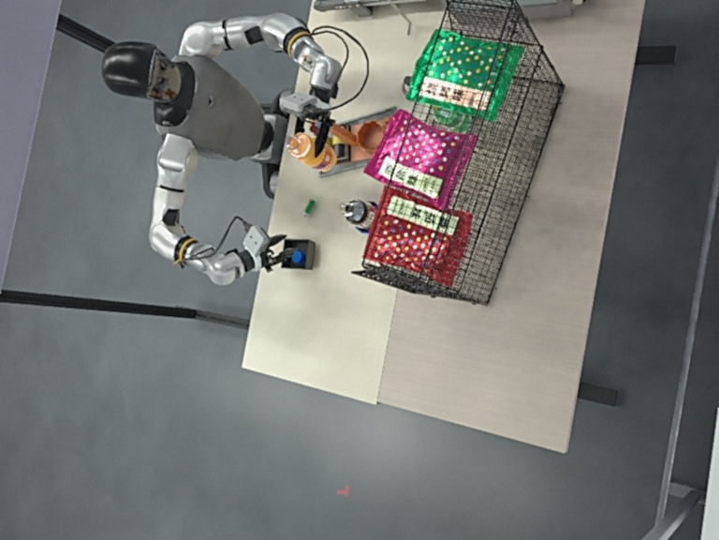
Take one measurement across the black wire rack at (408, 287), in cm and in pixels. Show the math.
True size ≈ 58.0 cm
Edge pixels: (419, 294), (519, 6)
Size in the image = √((519 - 419)² + (294 - 6)²) = 305 px
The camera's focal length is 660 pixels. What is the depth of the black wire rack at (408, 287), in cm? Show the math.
Depth = focal length × true size / size in the image = 660 × 58.0 / 305 = 125.5 cm
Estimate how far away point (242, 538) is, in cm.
259.6
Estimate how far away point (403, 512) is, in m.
2.288
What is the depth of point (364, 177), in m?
1.610
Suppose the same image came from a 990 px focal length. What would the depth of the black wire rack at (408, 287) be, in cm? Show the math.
Depth = focal length × true size / size in the image = 990 × 58.0 / 305 = 188.3 cm
